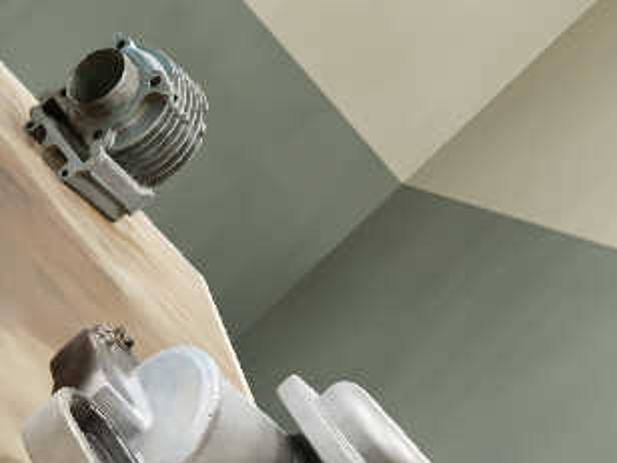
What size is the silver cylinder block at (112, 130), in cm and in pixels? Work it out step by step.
Actual size ≈ 13.1 cm
Edge pixels: (61, 182), (177, 66)
Size in pixels = √((177 − 61)² + (182 − 66)²) = 164 px
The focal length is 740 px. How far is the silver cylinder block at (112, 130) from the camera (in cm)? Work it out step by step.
Depth = focal length × actual size / size in pixels = 740 × 13.1 / 164 = 59.1 cm
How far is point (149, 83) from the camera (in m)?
0.59
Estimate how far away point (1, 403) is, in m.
0.20
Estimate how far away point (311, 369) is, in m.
1.87
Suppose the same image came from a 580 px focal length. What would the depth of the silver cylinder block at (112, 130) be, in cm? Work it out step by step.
Depth = focal length × actual size / size in pixels = 580 × 13.1 / 164 = 46.3 cm
